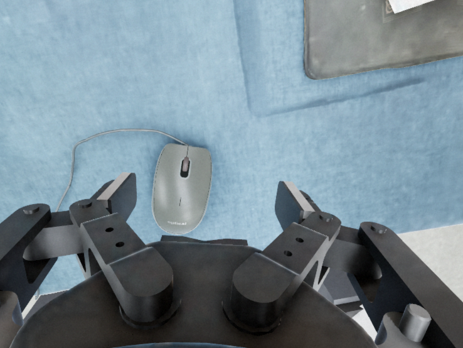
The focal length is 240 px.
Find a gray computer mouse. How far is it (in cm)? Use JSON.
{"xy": [178, 184], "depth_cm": 24.4}
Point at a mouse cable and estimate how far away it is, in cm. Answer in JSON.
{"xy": [126, 130], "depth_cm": 24.0}
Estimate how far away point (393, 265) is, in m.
0.078
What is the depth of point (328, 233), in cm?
9.3
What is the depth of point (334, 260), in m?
0.100
